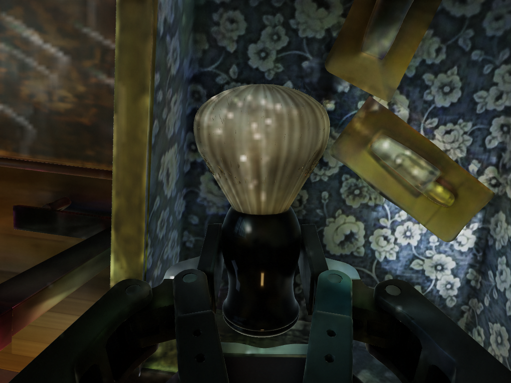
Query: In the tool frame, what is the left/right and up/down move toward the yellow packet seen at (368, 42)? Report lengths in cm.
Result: right 5 centimeters, up 9 centimeters
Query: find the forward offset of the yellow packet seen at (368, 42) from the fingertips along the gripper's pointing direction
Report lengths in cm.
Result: 3 centimeters
